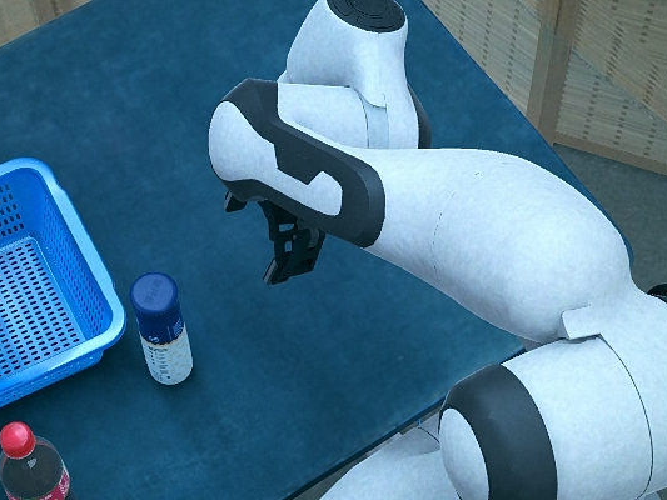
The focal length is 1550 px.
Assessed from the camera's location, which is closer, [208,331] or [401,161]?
[401,161]

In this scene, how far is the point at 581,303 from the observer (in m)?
0.980

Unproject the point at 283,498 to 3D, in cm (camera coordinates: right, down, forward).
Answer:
(-5.4, 26.8, 167.5)

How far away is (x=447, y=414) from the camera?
3.181ft

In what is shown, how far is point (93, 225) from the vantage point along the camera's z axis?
1846mm

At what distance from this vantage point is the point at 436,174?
1074mm

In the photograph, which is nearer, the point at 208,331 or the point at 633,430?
the point at 633,430

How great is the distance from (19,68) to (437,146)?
1.773 feet

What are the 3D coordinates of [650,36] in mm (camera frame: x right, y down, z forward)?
(507, -341, 2492)

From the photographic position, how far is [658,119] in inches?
104.71

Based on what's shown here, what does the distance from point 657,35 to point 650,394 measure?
5.332 feet

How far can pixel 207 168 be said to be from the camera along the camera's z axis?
74.21 inches

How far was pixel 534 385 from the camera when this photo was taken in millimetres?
947

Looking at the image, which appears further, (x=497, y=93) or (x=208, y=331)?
(x=497, y=93)

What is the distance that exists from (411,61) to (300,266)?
0.566m

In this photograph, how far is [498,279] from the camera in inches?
38.94

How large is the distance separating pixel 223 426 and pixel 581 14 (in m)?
1.110

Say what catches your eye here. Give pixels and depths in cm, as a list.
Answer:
- blue basket (45, 223): 179.2 cm
